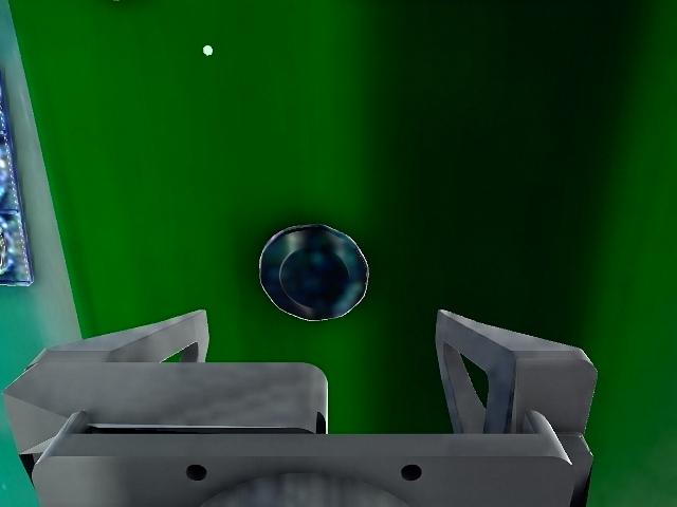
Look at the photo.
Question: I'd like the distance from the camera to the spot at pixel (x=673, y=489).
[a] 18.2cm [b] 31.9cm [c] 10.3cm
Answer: [b]

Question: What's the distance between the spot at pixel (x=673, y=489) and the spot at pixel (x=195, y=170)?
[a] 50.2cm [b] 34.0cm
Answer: [b]

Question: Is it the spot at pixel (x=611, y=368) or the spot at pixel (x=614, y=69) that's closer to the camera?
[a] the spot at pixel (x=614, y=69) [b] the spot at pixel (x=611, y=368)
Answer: [a]

